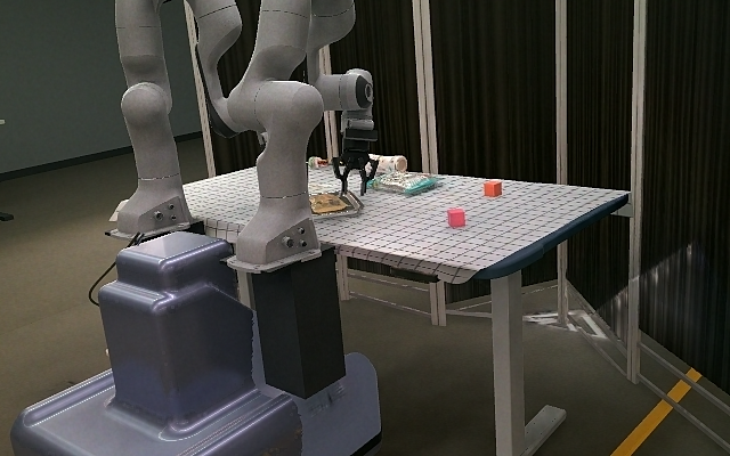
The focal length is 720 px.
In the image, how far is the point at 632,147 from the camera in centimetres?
221.4

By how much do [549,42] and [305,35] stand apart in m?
1.344

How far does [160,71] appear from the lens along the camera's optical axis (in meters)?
1.899

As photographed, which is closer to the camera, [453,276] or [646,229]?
[453,276]

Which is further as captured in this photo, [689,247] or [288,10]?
[689,247]

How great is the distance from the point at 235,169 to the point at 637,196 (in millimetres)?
1628

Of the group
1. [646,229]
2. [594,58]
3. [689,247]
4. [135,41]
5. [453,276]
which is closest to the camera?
[453,276]

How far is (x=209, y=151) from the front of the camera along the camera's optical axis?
9.882 ft

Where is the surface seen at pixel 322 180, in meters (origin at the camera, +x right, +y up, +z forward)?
(-0.142, 0.157, 2.393)

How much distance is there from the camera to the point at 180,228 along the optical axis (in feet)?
6.329

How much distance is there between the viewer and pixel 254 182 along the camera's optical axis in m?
2.445

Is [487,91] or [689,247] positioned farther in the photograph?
[487,91]

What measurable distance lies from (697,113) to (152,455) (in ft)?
5.226

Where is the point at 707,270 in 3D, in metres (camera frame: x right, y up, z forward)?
(0.928, -0.116, 1.956)

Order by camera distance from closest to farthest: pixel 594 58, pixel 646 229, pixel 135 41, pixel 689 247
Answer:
pixel 135 41, pixel 689 247, pixel 646 229, pixel 594 58

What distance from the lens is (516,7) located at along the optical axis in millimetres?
2586

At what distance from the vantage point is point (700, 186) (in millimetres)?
1937

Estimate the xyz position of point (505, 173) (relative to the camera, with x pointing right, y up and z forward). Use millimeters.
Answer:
(538, 207, 2759)

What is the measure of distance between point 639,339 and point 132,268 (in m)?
1.611

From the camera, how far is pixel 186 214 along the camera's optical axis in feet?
6.419

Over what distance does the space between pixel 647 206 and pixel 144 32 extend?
5.003 feet

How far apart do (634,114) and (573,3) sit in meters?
0.542

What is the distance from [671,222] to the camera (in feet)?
6.858
